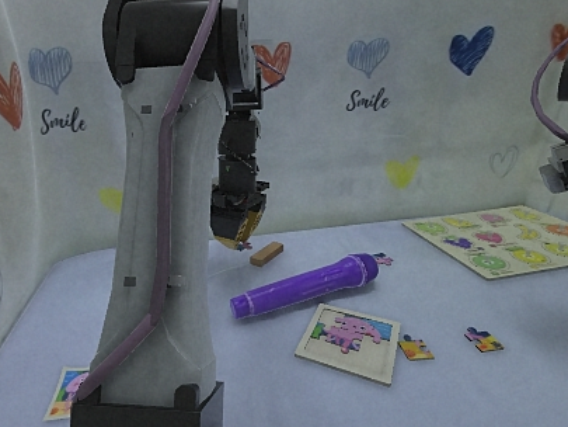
[request] Distance from the purple toy microphone at (240, 306) to the fruit puzzle board at (553, 266)? Use a full sentence.
[reply] The 3D distance between the fruit puzzle board at (553, 266) and the purple toy microphone at (240, 306) comes to 51.1 cm.
[request] Which sits further from the lens, the fruit puzzle board at (553, 266) or the purple toy microphone at (240, 306)? Use a full sentence.
[reply] From the camera's viewpoint, the farther of the purple toy microphone at (240, 306) and the fruit puzzle board at (553, 266) is the fruit puzzle board.
[request] What distance is there between the spot at pixel (348, 288) and the spot at pixel (75, 354)? Use a full sentence.
[reply] The distance from the spot at pixel (348, 288) to the spot at pixel (75, 354) is 39.9 cm.
[request] At what distance from the camera does the spot at pixel (124, 378) appear? Use a full sentence.
[reply] Along the camera's viewing axis, the spot at pixel (124, 378) is 17.4 cm out.
[request] Is the spot at pixel (348, 288) nearer the camera than the spot at pixel (192, 0) is?
[reply] No
[request] is the camera less than 30 cm away from the spot at pixel (75, 354)
[reply] No
